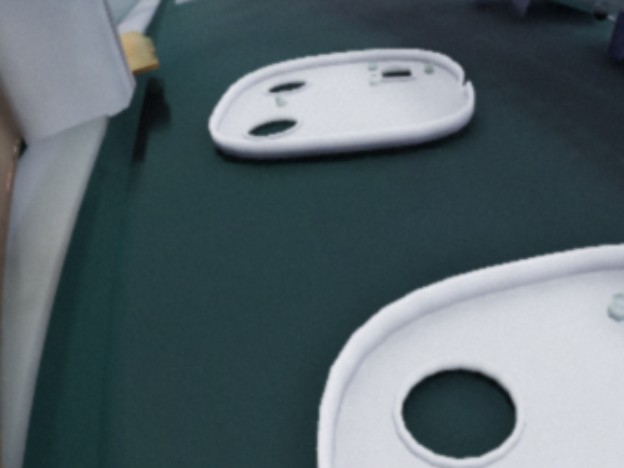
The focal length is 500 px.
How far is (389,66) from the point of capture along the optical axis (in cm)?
24.3

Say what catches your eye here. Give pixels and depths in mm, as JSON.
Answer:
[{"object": "grey metal post", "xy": [40, 68], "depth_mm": 170}]

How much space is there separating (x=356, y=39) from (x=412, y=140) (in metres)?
0.173

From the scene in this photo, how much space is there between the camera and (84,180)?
138mm

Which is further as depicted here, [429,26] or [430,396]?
[429,26]

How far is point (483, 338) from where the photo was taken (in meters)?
0.097

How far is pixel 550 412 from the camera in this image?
0.080 m

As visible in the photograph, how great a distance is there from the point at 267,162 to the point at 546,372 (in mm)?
126

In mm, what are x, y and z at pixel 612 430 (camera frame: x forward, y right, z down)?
(74, 55, 33)

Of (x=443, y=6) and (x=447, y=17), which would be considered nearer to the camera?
(x=447, y=17)

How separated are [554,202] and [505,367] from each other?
0.069 m

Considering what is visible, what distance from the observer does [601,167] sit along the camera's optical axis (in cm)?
15.0

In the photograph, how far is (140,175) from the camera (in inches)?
7.76

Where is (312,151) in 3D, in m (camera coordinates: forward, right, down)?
(0.175, 0.000, -0.029)

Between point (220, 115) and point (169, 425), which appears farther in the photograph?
point (220, 115)

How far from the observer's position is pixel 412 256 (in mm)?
126

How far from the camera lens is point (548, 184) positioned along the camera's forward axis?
146 mm

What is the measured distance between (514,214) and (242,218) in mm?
81
